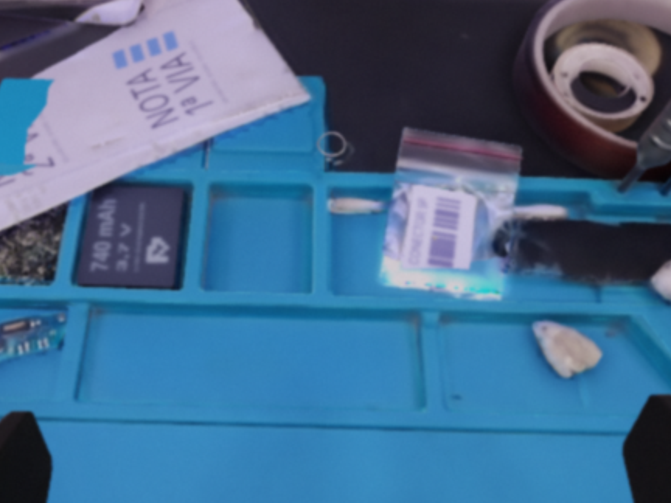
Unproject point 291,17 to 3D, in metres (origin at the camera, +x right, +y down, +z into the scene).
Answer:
(-0.019, -0.098, 0.280)

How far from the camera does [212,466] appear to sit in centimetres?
18.9

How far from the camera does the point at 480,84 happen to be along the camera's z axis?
269 mm

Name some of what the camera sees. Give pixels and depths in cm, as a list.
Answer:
- white receipts [126,103]: 24.0 cm
- small zip bag [457,176]: 23.0 cm

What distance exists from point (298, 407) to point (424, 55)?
156 mm

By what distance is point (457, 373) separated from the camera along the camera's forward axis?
8.20 inches

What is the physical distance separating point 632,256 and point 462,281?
2.34 inches

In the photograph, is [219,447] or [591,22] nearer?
[219,447]

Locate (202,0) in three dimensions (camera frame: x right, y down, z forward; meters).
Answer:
(-0.056, -0.104, 0.276)

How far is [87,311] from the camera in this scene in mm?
205

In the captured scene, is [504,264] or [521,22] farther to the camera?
[521,22]

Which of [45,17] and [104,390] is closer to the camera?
[104,390]

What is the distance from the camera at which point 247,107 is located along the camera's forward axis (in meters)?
0.240

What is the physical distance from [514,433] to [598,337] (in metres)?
0.045

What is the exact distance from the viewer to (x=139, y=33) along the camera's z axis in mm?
268

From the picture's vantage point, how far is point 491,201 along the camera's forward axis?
0.229m

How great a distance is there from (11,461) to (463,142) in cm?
18.2

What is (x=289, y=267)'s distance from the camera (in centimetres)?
22.1
